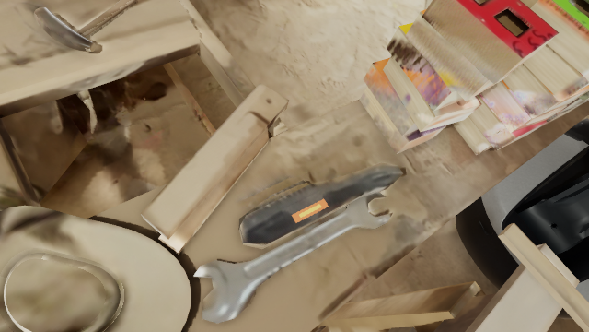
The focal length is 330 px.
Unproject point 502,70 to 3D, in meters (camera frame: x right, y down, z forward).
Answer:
(0.213, -0.098, 0.344)

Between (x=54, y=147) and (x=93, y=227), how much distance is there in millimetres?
265

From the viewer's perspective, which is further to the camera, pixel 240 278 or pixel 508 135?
pixel 508 135

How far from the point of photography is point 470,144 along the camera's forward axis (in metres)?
0.559

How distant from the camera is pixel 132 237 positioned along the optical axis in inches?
14.63

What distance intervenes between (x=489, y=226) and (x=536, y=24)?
95.4 centimetres

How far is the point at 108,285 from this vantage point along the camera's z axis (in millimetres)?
344

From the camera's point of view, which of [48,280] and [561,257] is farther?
[561,257]

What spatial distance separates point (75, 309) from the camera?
1.063 ft

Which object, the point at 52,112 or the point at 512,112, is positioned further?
the point at 52,112

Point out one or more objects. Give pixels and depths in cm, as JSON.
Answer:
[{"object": "wooden offcut", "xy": [226, 140], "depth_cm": 45.0}, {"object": "red block", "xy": [515, 32], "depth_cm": 38.4}, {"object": "silver wrench", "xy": [235, 292], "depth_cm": 38.2}, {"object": "hammer", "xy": [59, 31], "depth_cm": 47.1}]

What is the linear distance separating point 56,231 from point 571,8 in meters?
0.628

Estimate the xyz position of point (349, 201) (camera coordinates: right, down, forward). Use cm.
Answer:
(7.2, 4.7, 44.3)

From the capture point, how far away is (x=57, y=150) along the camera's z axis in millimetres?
545

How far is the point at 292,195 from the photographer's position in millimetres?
431

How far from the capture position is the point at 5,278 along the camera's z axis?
0.334 meters

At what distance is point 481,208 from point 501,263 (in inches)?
7.46

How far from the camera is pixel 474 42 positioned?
0.352m
